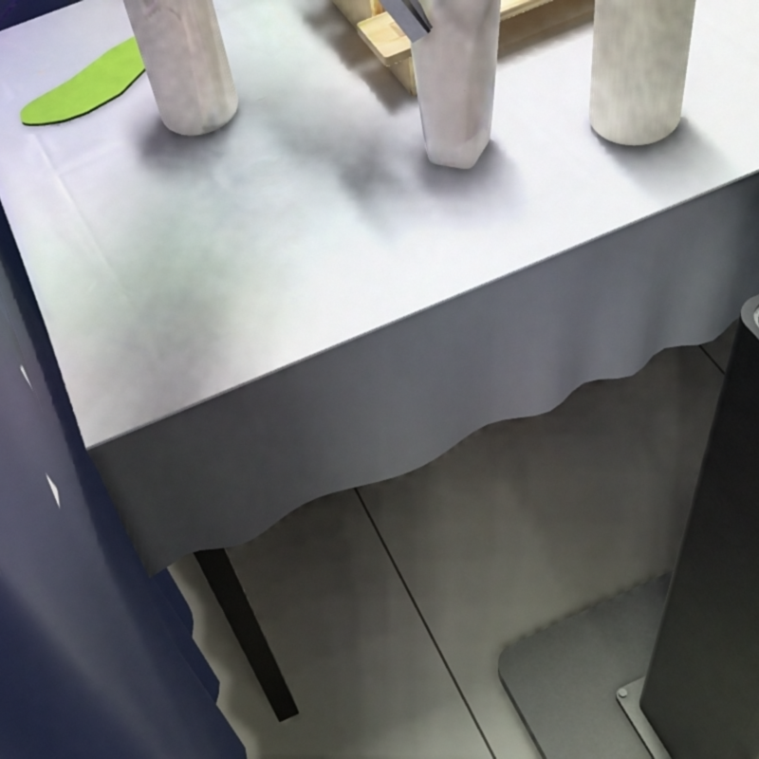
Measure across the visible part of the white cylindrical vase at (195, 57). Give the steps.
True size: about 7.6 cm
Opposite edges: (146, 71), (225, 50)
Size in pixels = sqrt((225 - 146)^2 + (71 - 50)^2) = 82 px
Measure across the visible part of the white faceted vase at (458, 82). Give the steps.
True size: about 6.8 cm
Opposite edges: (415, 79), (495, 85)
Size in pixels = sqrt((495 - 415)^2 + (85 - 79)^2) = 80 px
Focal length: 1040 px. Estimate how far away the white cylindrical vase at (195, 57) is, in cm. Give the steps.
Depth = focal length * true size / size in pixels = 1040 * 7.6 / 82 = 96.4 cm
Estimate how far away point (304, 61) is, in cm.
105.6
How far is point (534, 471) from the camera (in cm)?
157.7
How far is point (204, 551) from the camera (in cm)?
102.8
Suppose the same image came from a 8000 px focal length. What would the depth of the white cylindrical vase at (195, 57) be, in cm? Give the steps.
Depth = focal length * true size / size in pixels = 8000 * 7.6 / 82 = 741.5 cm
